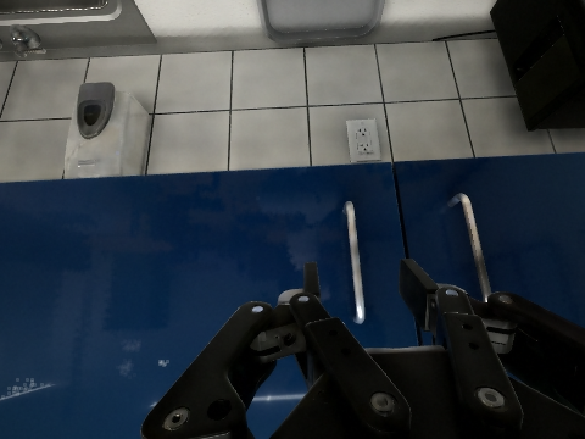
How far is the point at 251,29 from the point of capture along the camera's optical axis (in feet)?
2.56

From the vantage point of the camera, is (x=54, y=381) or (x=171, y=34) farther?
(x=171, y=34)

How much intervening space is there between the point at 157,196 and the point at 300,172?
148 mm

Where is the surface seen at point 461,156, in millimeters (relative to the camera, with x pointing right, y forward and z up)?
(420, 691, 155)

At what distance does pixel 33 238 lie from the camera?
0.30 meters

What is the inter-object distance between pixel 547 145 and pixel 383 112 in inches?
16.31

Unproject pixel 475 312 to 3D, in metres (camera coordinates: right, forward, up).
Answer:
(0.073, 0.111, -0.037)

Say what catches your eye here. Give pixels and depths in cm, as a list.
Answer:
- grey dispenser panel (92, 116): 66.4 cm

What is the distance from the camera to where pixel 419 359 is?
0.283 ft

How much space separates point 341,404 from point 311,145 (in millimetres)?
695

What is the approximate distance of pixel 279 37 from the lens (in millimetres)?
782

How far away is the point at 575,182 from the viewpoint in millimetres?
279

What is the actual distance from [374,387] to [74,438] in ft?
0.97

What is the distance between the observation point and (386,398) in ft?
0.22

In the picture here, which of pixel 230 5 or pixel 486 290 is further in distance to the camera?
pixel 230 5

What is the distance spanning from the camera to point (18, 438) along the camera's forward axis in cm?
25.1

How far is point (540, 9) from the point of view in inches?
22.39

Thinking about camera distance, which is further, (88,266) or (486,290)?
(88,266)
